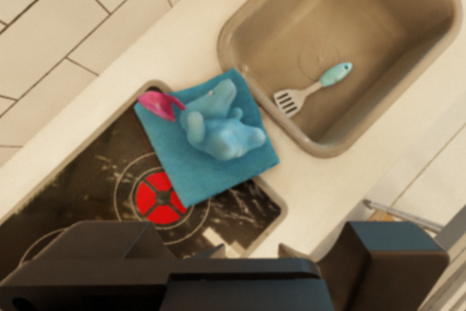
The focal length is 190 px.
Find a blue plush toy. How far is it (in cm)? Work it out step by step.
Pixel: (209, 123)
Edges: (187, 136), (231, 81)
Span in the image = √((231 − 187)² + (136 − 81)²) = 70 px
Actual span ≈ 5.8 cm
Distance from the camera = focal length × actual span / span in the image = 190 × 5.8 / 70 = 15.7 cm
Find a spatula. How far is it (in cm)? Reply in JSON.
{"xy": [328, 75], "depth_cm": 26.5}
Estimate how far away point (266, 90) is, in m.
0.268
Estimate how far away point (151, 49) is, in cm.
19.4
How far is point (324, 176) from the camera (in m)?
0.209
